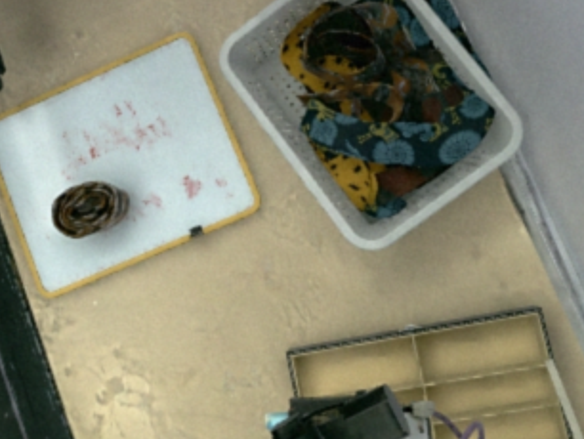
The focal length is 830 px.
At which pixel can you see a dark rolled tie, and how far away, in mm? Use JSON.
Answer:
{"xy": [111, 197], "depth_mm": 1140}

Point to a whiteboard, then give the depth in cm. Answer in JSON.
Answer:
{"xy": [83, 125], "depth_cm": 122.3}

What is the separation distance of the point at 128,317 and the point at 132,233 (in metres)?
0.123

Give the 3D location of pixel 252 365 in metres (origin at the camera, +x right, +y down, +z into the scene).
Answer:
(-0.057, 0.206, 1.198)

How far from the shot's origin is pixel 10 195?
122.8 centimetres

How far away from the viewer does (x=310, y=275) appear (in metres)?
1.196

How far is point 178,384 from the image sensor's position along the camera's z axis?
1.205 m

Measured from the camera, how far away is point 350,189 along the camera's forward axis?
3.708 feet

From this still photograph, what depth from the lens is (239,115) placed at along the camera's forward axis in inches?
47.74

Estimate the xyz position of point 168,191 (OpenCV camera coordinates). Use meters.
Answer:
(-0.181, -0.041, 1.209)

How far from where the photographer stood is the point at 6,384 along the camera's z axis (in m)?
1.217

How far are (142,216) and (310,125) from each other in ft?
0.947

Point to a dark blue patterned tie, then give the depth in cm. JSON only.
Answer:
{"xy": [441, 144], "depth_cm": 110.0}

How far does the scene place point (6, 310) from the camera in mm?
1224

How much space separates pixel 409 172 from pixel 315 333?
0.264m

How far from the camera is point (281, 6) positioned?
1110mm

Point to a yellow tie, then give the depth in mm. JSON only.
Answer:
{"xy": [361, 184], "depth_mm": 1130}

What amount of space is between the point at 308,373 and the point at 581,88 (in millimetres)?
542
